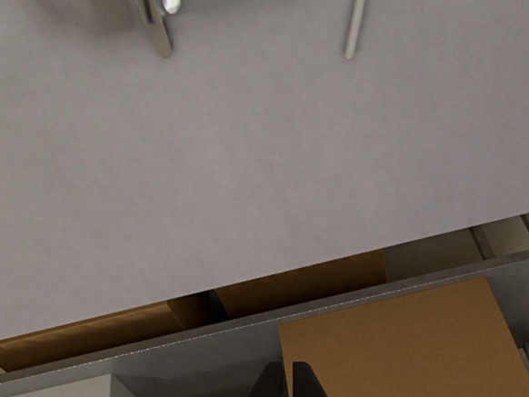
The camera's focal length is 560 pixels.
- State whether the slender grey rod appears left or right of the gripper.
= right
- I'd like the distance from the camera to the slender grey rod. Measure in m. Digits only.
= 0.440
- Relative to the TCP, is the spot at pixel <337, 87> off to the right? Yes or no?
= Yes
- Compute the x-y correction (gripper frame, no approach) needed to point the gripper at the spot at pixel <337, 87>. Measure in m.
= 0.042 to the right, 0.043 down
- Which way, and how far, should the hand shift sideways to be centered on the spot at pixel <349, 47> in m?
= 0.049 to the right
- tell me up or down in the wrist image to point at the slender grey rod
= up
